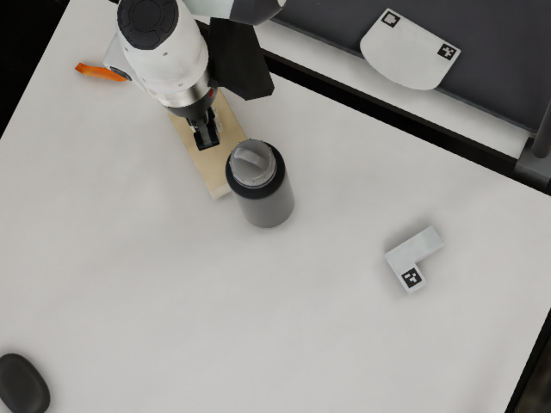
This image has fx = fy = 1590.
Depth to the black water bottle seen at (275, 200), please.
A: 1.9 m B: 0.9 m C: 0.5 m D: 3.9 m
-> A
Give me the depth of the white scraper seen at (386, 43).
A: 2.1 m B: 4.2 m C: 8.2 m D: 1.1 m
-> A
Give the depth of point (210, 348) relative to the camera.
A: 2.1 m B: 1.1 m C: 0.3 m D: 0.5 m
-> A
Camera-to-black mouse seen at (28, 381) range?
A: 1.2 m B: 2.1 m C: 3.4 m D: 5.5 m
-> B
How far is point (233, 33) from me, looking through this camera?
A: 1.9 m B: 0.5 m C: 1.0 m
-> A
